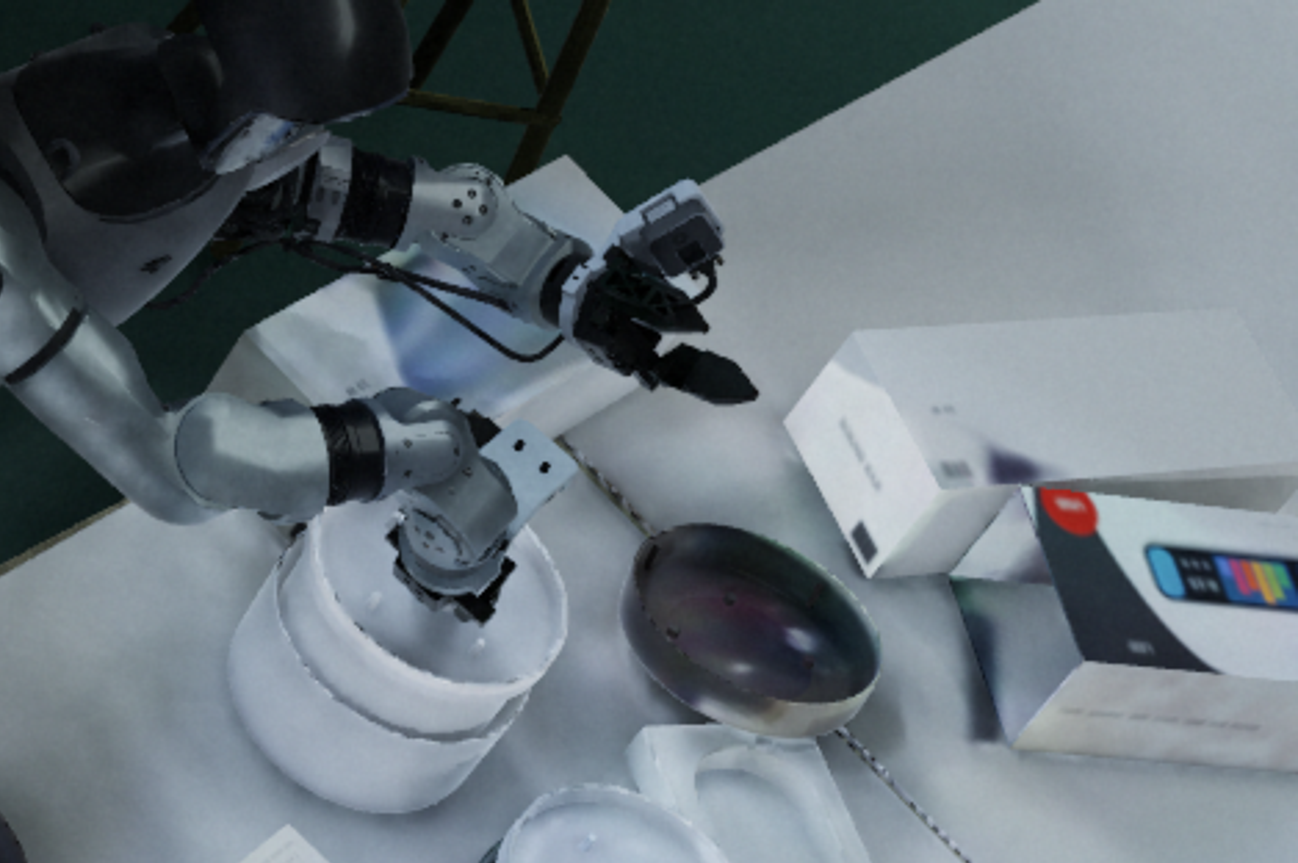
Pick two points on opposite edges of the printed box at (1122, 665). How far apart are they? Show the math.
Physical span ~ 17.4 cm
Opposite edges: (1114, 757), (1137, 498)
Span in the image = sqrt((1137 - 1114)**2 + (757 - 498)**2) = 260 px
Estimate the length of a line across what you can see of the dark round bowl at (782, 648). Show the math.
Physical span ~ 18.0 cm
Opposite edges: (628, 571), (868, 691)
Span in the image = sqrt((868 - 628)**2 + (691 - 571)**2) = 268 px
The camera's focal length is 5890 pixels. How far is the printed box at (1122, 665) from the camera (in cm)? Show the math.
Depth = focal length * physical span / span in the image = 5890 * 17.4 / 260 = 394.2 cm
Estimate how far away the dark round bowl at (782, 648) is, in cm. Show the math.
Depth = focal length * physical span / span in the image = 5890 * 18.0 / 268 = 395.6 cm
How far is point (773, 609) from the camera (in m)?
3.837
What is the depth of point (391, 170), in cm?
362.3
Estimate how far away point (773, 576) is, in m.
3.853
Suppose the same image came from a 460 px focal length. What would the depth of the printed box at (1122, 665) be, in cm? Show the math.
Depth = focal length * physical span / span in the image = 460 * 17.4 / 260 = 30.8 cm
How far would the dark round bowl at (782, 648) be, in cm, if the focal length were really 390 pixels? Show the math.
Depth = focal length * physical span / span in the image = 390 * 18.0 / 268 = 26.2 cm
